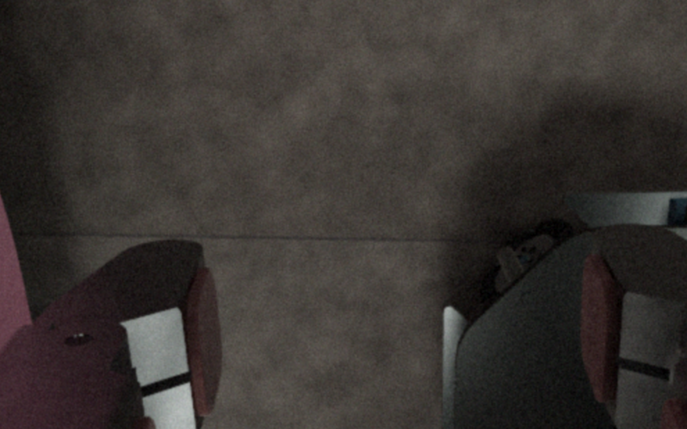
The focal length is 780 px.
**Question:** For this image, determine the depth of pixel <250, 10>. Give it in cm. No need to be exact. Tell me briefly.
**Answer:** I'd say 96 cm.

**Question:** in the picture how much farther away pixel <54, 31> is than pixel <136, 254>
Give it in cm. No need to be exact. Tell me briefly.
**Answer:** My estimate is 77 cm.

**Question:** Camera distance of pixel <239, 172> in cm? No need to be exact. Tell me briefly.
**Answer:** Depth: 102 cm.

**Question:** Camera distance of pixel <74, 360> in cm? No need to be exact. Tell me briefly.
**Answer:** 14 cm.

**Question:** Find the distance between pixel <22, 220> and the camera. Give it in cm. No need to be exact. Tell me briefly.
**Answer:** 104 cm or so.

